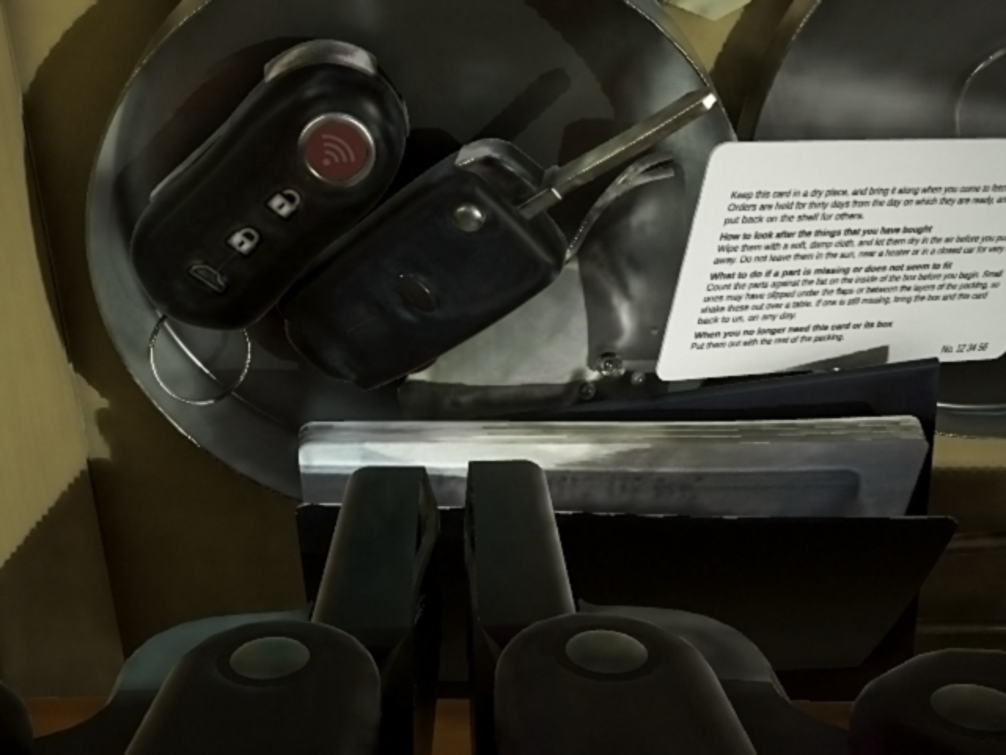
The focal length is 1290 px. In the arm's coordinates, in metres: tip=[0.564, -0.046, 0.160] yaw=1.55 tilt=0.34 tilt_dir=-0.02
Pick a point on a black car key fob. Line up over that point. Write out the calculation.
Black car key fob: at (234, 233)
Where the gripper would land: (446, 14)
Offset right in the image ≈ -0.041 m
Offset up in the image ≈ -0.037 m
Image right, in the arm's axes = (cos(yaw), sin(yaw)) = (cos(1.55), sin(1.55)) = (0.021, 1.000)
Image up, in the arm's axes = (-sin(yaw), cos(yaw)) = (-1.000, 0.021)
Move = offset right × image right + offset up × image up = -0.041 × (0.021, 1.000) + (-0.037) × (-1.000, 0.021) = (0.036, -0.042) m
New position = tip + move = (0.564, -0.046) + (0.036, -0.042) = (0.600, -0.088) m
Length of the move = √(0.036² + (-0.042)²) = 0.055 m
Already lined up (within 0.02 m)? 0.055 ≥ 0.02, so no
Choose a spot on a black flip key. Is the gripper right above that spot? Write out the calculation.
Black flip key: at (359, 301)
Where the gripper would land: (446, 14)
Offset right in the image ≈ -0.018 m
Offset up in the image ≈ -0.052 m
Image right, in the arm's axes = (cos(yaw), sin(yaw)) = (cos(1.55), sin(1.55)) = (0.021, 1.000)
Image up, in the arm's axes = (-sin(yaw), cos(yaw)) = (-1.000, 0.021)
Move = offset right × image right + offset up × image up = -0.018 × (0.021, 1.000) + (-0.052) × (-1.000, 0.021) = (0.052, -0.019) m
New position = tip + move = (0.564, -0.046) + (0.052, -0.019) = (0.616, -0.065) m
Length of the move = √(0.052² + (-0.019)²) = 0.055 m
Lined up (within 0.02 m)? 0.055 ≥ 0.02, so no
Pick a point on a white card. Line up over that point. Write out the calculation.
White card: at (793, 296)
Where the gripper would land: (446, 14)
Offset right in the image ≈ 0.069 m
Offset up in the image ≈ -0.051 m
Image right, in the arm's axes = (cos(yaw), sin(yaw)) = (cos(1.55), sin(1.55)) = (0.021, 1.000)
Image up, in the arm's axes = (-sin(yaw), cos(yaw)) = (-1.000, 0.021)
Move = offset right × image right + offset up × image up = 0.069 × (0.021, 1.000) + (-0.051) × (-1.000, 0.021) = (0.052, 0.068) m
New position = tip + move = (0.564, -0.046) + (0.052, 0.068) = (0.616, 0.022) m
Length of the move = √(0.052² + 0.068²) = 0.086 m
Already lined up (within 0.02 m)? 0.086 ≥ 0.02, so no
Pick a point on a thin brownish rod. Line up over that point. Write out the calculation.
Thin brownish rod: at (959, 541)
Where the gripper would land: (446, 14)
Offset right in the image ≈ 0.125 m
Offset up in the image ≈ -0.129 m
Image right, in the arm's axes = (cos(yaw), sin(yaw)) = (cos(1.55), sin(1.55)) = (0.021, 1.000)
Image up, in the arm's axes = (-sin(yaw), cos(yaw)) = (-1.000, 0.021)
Move = offset right × image right + offset up × image up = 0.125 × (0.021, 1.000) + (-0.129) × (-1.000, 0.021) = (0.132, 0.122) m
New position = tip + move = (0.564, -0.046) + (0.132, 0.122) = (0.696, 0.076) m
Length of the move = √(0.132² + 0.122²) = 0.180 m
Already lined up (within 0.02 m)? 0.180 ≥ 0.02, so no
